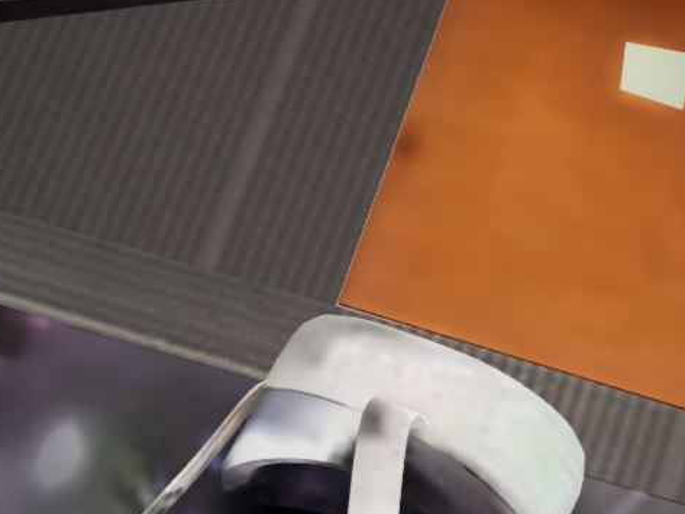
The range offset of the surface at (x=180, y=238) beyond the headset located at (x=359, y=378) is 1.00 m.
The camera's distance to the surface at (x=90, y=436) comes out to 1.72 m.
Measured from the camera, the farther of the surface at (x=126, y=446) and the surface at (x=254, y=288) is the surface at (x=254, y=288).
